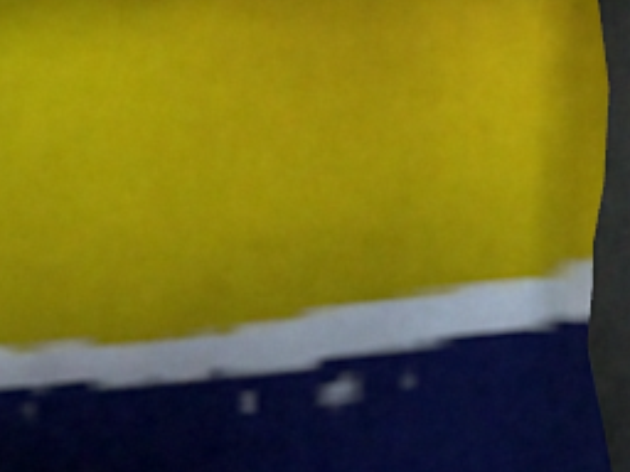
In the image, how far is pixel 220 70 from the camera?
16.8cm

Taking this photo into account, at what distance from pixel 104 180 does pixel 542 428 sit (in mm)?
69

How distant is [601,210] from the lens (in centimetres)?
18.5

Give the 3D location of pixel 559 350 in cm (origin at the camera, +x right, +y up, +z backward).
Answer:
(3.2, -1.5, -19.1)

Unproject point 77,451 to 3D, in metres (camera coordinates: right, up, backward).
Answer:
(-0.031, -0.028, -0.186)

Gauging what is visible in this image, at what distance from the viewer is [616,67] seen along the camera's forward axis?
177 mm

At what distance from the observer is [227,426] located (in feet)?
0.618

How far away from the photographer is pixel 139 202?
173 mm

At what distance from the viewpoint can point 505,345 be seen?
19.0 cm

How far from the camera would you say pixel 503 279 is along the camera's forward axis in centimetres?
18.6

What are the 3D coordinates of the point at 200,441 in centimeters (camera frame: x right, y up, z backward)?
(-1.5, -2.7, -18.9)

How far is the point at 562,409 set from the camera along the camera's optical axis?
19.5 centimetres

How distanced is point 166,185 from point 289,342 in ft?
0.089

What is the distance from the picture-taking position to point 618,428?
20.0cm
